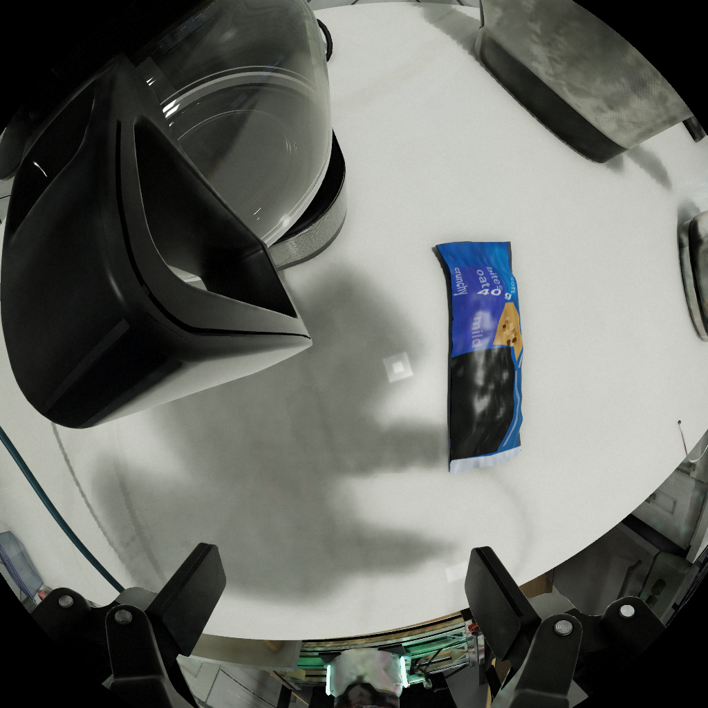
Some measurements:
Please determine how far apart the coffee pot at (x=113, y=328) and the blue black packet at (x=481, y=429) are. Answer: About 0.174 m.
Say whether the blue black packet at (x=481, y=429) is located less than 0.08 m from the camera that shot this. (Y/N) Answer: N.
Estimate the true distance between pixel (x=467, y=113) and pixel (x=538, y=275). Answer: About 0.139 m.
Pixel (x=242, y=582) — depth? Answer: About 0.177 m.
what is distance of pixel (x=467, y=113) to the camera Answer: About 0.155 m.
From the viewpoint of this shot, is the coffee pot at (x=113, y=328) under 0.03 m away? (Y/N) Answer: Y.
